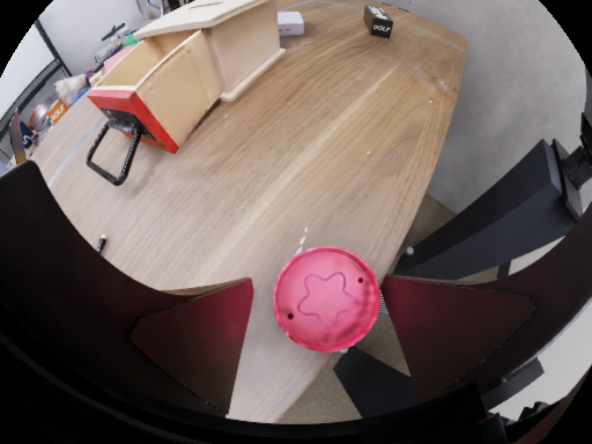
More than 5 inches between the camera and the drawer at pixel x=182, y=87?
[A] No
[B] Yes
B
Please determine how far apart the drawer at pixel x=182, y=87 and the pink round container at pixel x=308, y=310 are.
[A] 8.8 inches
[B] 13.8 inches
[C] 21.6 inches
A
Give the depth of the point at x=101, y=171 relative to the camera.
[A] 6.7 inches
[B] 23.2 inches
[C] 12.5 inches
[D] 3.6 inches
A
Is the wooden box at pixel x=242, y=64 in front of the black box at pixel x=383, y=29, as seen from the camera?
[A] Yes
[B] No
A
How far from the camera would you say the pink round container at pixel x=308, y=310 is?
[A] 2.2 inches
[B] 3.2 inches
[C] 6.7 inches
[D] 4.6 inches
D
